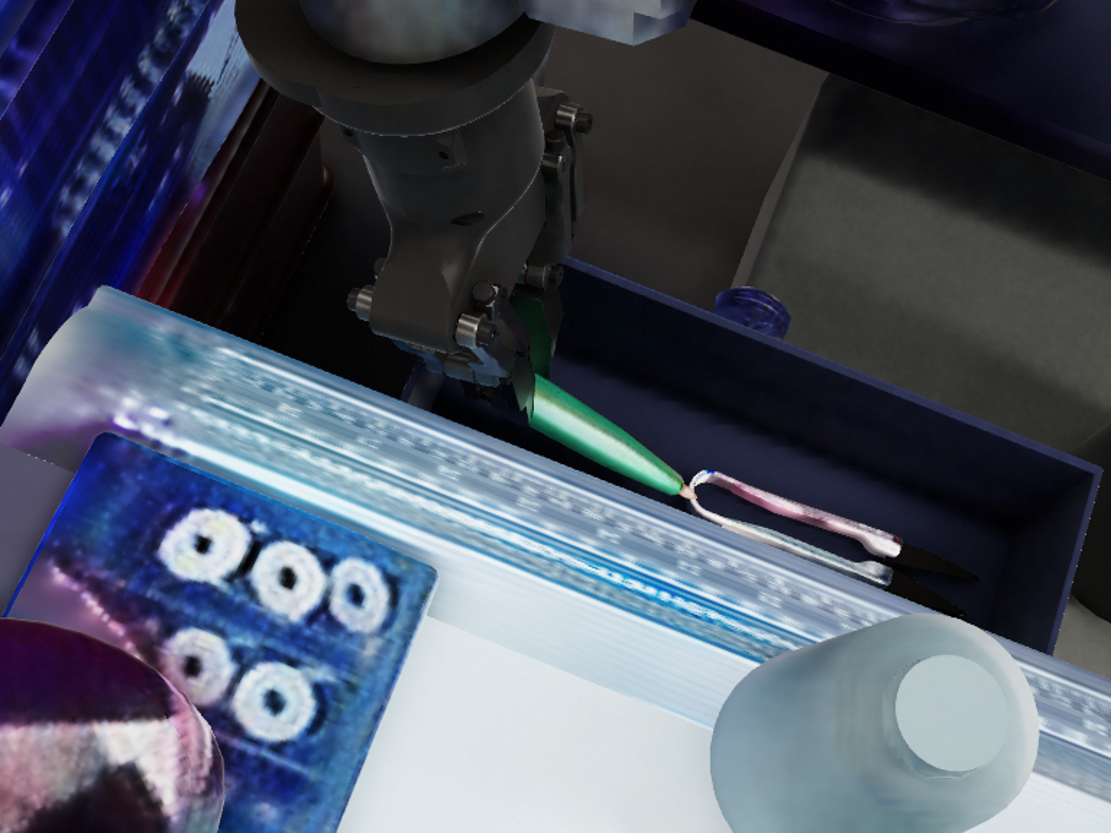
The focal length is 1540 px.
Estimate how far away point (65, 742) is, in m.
0.394
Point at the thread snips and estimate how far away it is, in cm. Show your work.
Location: (891, 543)
Endpoints: (693, 478), (979, 580)
Size in pixels = √((979 - 693)² + (580 - 478)²) = 304 px
Actual size ≈ 11.2 cm
Depth = focal length · actual size / size in pixels = 1540 · 11.2 / 304 = 56.7 cm
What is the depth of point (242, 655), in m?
0.422
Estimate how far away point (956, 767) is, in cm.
32.4
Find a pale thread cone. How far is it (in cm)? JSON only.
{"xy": [857, 748], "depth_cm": 33.4}
